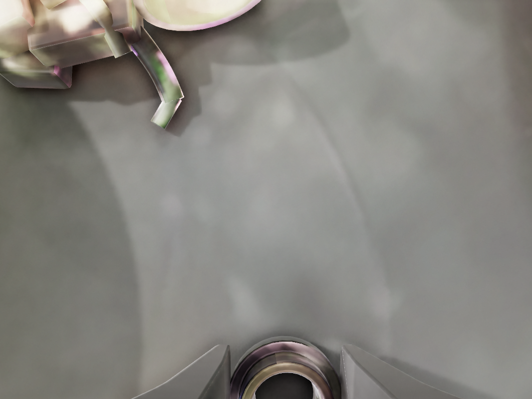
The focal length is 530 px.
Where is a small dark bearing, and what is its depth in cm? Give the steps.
Location: (273, 358)
Edges: (235, 367), (333, 367)
Apparent size = 333 - 235 = 98 px
True size: about 2.1 cm
Distance from the camera = focal length * true size / apparent size = 530 * 2.1 / 98 = 11.4 cm
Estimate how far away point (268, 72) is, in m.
0.134
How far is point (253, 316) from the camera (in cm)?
12.5
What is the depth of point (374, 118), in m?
0.132
